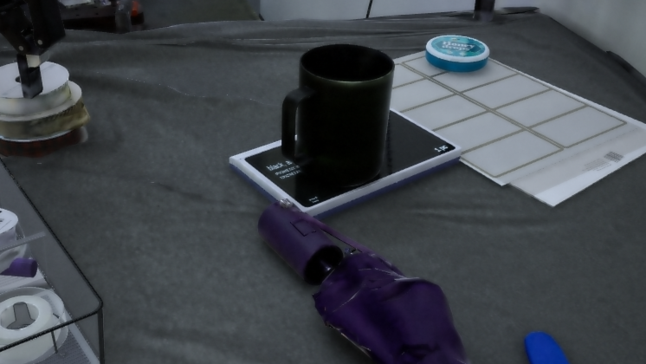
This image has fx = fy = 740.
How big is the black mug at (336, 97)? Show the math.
Actual span ≈ 12.8 cm
Edges: (326, 185), (343, 44)
Span in pixels = √((343 - 326)² + (185 - 44)²) = 142 px
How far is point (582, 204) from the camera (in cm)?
68.0
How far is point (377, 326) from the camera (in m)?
0.47
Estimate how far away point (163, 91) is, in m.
0.83
